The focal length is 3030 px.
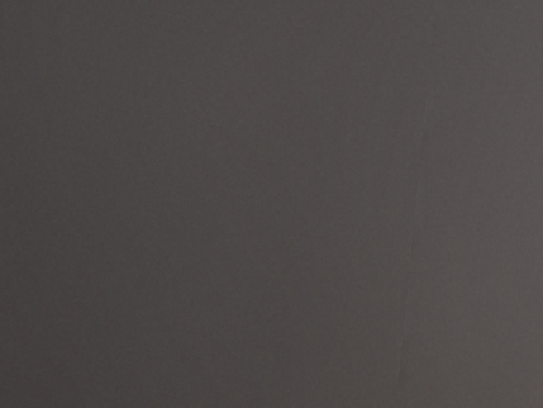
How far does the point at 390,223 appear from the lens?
15.320ft

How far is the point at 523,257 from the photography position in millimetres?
4900

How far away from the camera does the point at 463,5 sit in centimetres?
466.3

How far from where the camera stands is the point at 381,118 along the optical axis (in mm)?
4598

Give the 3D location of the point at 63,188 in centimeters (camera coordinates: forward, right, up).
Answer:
(423.7, -28.9, 2.2)

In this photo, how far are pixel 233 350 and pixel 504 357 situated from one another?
599 mm

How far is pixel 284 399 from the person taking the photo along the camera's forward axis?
4.621 m

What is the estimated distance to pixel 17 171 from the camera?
13.704 feet

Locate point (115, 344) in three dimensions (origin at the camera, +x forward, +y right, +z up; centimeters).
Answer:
(437.3, -22.4, -20.2)

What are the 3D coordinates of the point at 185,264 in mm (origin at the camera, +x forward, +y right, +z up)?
(4420, -125, -88)

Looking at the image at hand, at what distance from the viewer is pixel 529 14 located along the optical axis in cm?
476.2

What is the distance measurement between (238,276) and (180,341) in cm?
13.3

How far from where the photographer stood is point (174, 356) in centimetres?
445.2

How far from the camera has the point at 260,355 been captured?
4.564 metres

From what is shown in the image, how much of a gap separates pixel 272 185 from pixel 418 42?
1.088ft
